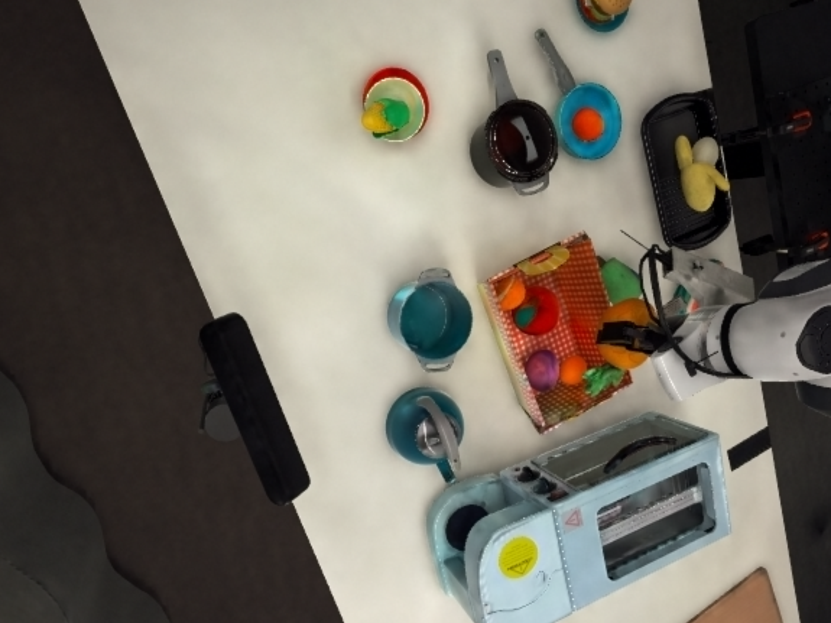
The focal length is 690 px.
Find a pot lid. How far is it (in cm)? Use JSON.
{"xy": [516, 156], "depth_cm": 96.8}
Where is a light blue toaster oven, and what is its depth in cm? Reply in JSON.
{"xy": [490, 551], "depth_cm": 94.8}
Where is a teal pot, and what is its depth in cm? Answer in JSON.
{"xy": [437, 325], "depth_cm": 107.5}
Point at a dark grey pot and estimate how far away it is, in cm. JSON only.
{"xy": [479, 153], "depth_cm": 99.6}
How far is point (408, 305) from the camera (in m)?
1.05
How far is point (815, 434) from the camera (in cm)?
257.2
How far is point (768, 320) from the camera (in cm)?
70.9
